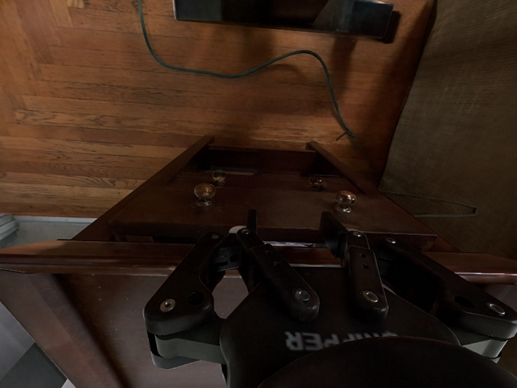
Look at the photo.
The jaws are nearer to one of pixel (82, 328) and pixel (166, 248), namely pixel (166, 248).
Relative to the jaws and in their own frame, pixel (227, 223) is 6.0 cm to the left, 2.5 cm down and 3.9 cm forward.
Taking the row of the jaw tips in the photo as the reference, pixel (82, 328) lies below it.
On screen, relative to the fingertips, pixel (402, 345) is lower.
